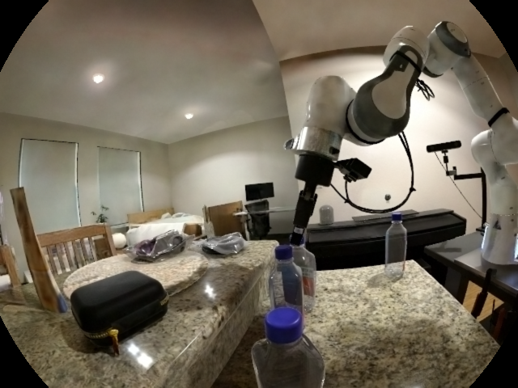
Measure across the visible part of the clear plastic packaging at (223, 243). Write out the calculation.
True size: about 13.1 cm
Endpoints: (201, 248), (245, 240)
Apparent size = sqrt((245 - 201)^2 + (248 - 240)^2) = 45 px
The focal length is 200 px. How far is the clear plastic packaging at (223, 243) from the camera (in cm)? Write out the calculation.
Distance from the camera = focal length * true size / apparent size = 200 * 13.1 / 45 = 58.2 cm
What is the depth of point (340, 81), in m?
0.33
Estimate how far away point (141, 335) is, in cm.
17.0
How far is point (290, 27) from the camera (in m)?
1.22
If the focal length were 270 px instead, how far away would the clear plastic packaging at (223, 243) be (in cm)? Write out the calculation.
Distance from the camera = focal length * true size / apparent size = 270 * 13.1 / 45 = 78.6 cm
